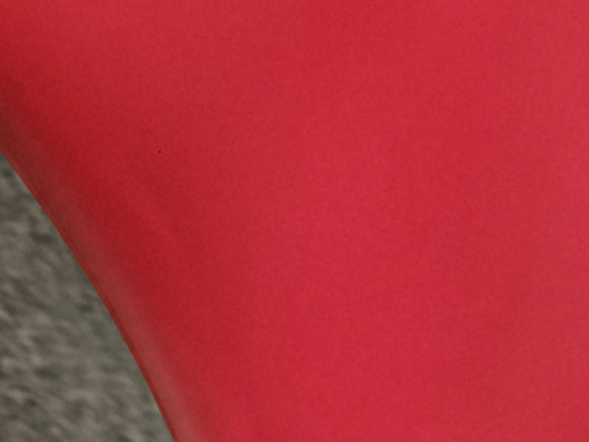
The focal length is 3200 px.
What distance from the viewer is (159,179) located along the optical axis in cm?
75.9

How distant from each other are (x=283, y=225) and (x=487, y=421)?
0.318 ft

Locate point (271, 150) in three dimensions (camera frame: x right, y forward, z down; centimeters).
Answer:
(-0.5, 73.4, -1.6)

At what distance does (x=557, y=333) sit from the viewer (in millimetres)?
633

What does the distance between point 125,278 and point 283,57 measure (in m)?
0.078

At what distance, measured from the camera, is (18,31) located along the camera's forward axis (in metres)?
0.790

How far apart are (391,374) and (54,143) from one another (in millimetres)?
143

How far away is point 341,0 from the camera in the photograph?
0.725 meters

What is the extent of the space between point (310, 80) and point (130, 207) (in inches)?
2.58

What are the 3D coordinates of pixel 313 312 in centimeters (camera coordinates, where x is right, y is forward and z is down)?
(0.4, 71.3, 2.0)

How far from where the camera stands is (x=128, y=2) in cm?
76.7

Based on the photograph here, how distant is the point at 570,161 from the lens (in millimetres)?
650

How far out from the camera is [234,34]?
74.7 cm

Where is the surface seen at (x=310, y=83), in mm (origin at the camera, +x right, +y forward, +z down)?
(4, 729, -31)

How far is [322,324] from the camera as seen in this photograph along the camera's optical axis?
27.94 inches

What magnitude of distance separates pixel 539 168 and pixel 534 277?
0.025 metres

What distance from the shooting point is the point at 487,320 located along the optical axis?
0.663 meters
